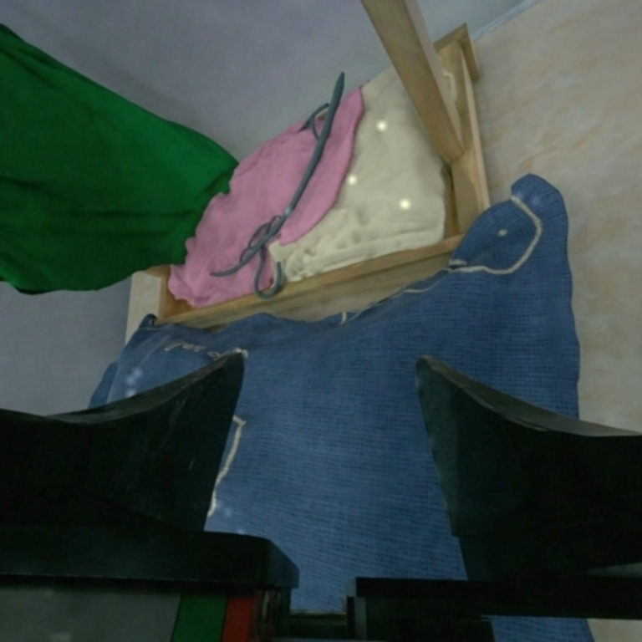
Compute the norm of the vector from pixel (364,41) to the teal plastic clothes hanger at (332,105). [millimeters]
130mm
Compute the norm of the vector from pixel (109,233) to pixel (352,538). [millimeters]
479mm
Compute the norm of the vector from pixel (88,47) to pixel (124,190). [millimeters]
174mm
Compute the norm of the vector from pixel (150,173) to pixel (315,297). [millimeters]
301mm
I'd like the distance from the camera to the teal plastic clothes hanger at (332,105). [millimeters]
371mm
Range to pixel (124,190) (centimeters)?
45.0cm
